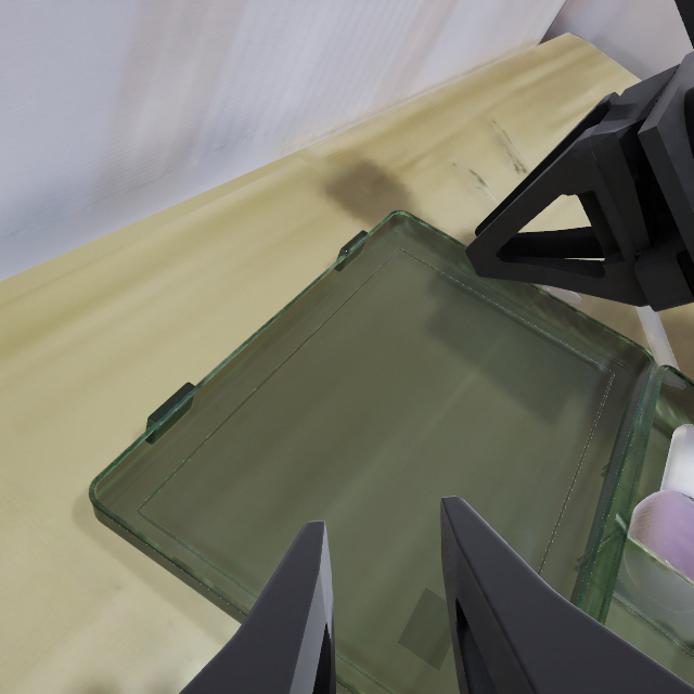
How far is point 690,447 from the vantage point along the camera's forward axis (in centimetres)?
29.5

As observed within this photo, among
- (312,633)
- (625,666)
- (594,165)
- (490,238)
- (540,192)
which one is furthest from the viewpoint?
(490,238)

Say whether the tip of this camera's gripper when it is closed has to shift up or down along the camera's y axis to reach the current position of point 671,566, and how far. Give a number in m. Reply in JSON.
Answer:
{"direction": "down", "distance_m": 0.041}

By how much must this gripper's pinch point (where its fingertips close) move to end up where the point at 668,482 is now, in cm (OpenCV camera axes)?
(12.0, 2.3, 16.9)

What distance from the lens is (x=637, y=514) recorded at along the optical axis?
10.39 inches

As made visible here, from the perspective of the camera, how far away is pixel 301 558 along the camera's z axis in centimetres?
9.5

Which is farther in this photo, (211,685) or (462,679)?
(462,679)

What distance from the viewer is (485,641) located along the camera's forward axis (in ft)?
0.257

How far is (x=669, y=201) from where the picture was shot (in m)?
0.223

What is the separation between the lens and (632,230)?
25.6cm

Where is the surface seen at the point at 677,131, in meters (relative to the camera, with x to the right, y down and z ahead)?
(0.105, -0.068, 0.230)

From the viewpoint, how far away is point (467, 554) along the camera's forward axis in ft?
0.282

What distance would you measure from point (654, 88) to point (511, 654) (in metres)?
0.264

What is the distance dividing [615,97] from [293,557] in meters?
0.253

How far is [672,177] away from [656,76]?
0.088 m

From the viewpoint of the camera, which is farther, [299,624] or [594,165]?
[594,165]

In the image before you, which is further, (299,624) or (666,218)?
(666,218)

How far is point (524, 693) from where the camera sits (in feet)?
0.205

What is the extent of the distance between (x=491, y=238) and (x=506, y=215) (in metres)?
0.014

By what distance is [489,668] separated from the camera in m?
0.077

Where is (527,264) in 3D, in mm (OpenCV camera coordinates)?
(75, -34, 300)

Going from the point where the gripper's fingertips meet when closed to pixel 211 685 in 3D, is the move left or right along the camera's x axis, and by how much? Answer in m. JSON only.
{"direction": "left", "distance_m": 0.019}

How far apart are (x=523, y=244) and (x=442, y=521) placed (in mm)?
231

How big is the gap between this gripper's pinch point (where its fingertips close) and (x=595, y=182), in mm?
184

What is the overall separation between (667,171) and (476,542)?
6.74 inches

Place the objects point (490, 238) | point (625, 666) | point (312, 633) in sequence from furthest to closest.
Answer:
1. point (490, 238)
2. point (312, 633)
3. point (625, 666)

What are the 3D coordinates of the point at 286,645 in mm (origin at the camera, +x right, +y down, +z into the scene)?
(-6, 31, 74)
